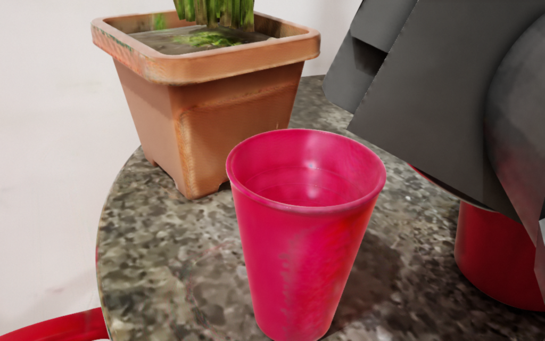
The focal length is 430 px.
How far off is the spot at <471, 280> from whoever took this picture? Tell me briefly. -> From the lens, the spot at <471, 280> is about 336 mm away.
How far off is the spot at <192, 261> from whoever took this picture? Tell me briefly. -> From the lens, the spot at <192, 261> is about 353 mm away.
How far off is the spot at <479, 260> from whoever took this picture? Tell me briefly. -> From the lens, the spot at <479, 260> is about 320 mm away.
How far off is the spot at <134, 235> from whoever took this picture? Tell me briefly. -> From the lens, the spot at <134, 235> is about 379 mm away.
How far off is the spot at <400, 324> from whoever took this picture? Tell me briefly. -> From the lens, the spot at <400, 324> is about 305 mm away.
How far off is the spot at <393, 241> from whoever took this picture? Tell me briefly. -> From the lens, the spot at <393, 241> is about 383 mm away.
